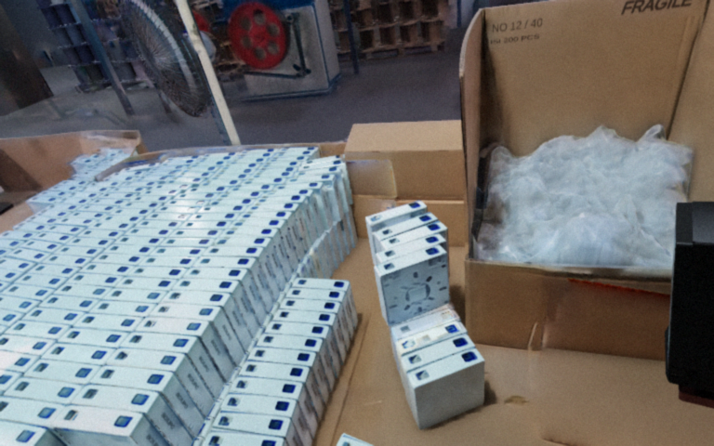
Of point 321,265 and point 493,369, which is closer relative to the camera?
point 493,369

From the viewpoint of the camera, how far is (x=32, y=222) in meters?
0.713

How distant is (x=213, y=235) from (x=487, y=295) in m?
0.388

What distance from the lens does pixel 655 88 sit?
581 mm

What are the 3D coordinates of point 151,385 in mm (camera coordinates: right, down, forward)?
(-194, 153, 375)

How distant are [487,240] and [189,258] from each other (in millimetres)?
396

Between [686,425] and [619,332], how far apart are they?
0.108 m

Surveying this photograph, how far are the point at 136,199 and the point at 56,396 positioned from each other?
0.418m

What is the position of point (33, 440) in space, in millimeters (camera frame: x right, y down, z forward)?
(-280, 189, 345)

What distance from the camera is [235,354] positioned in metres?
0.478

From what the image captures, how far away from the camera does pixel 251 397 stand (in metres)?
0.447

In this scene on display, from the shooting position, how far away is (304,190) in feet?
2.136

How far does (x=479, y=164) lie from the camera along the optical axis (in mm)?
687

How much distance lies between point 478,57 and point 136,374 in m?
0.581

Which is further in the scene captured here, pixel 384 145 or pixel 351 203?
pixel 351 203

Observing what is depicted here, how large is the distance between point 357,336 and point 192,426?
0.259m

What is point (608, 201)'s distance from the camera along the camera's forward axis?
55.3 cm

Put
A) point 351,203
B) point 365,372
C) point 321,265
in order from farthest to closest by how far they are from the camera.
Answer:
point 351,203
point 321,265
point 365,372

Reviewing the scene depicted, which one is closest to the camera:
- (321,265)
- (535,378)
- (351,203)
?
(535,378)

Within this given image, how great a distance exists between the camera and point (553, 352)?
528mm

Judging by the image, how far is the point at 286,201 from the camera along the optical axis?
62.6cm

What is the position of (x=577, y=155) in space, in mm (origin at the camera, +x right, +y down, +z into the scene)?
(330, -101, 596)

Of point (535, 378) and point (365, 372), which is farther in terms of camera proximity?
point (365, 372)
